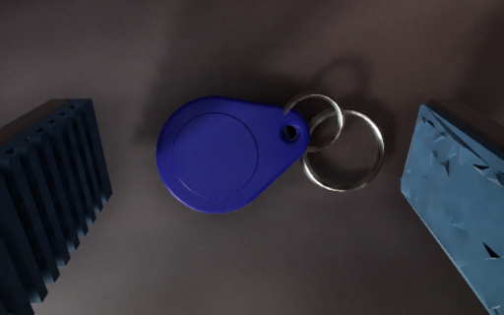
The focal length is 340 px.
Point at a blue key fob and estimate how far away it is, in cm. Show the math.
Position in the image: (218, 153)
Edge pixels: (156, 157), (385, 146)
Span in pixels = √((385 − 156)² + (157 − 146)²) = 229 px
Physical span ≈ 6.0 cm
Distance = focal length × physical span / span in pixels = 340 × 6.0 / 229 = 8.9 cm
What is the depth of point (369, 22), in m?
0.088
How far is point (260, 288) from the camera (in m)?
0.095
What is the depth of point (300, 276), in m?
0.095
